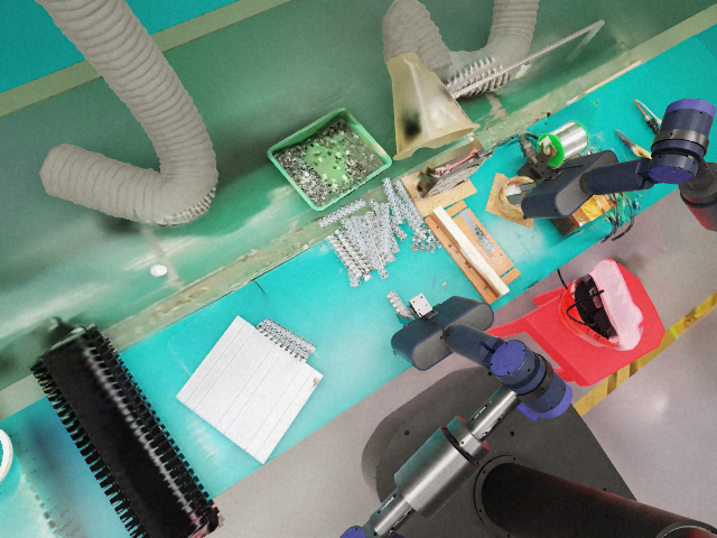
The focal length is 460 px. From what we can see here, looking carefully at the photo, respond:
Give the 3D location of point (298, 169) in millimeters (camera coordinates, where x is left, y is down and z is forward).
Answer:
(127, -209, 966)

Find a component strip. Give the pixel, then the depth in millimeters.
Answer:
[463, 214], 972 millimeters

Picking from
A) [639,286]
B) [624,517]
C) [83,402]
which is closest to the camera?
[624,517]

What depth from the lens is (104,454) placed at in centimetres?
75.1

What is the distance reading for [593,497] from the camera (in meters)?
0.800

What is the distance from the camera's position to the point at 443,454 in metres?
0.590

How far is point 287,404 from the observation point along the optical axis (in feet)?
2.719

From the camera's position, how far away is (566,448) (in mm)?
1218

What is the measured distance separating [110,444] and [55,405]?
0.361 ft

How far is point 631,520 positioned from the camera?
683mm

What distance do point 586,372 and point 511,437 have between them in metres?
0.267

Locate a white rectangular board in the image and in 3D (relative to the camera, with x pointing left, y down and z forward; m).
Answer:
(255, 380), at (0.187, 0.203, 0.833)

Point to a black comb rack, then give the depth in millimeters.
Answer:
(126,428), 757 millimeters

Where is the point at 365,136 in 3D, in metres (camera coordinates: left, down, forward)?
(-0.016, -0.286, 0.986)

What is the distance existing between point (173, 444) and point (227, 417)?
0.101m

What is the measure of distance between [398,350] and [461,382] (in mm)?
548

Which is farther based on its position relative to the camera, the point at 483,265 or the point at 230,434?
the point at 483,265

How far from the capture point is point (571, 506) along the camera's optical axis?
812mm

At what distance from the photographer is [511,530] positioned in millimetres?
1008
